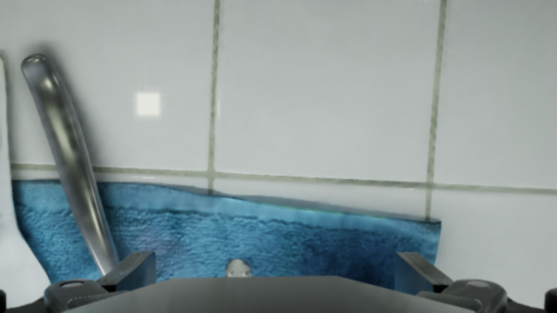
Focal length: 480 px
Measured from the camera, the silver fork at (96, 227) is 8.9 inches away.
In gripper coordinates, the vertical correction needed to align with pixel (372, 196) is 0.7 inches up.
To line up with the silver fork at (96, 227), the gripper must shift left.
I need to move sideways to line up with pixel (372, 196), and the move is 1.9 inches right.
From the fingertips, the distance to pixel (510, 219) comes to 5.9 inches.
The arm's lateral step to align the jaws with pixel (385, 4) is 2.1 inches right.
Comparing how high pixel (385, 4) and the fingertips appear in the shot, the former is higher.
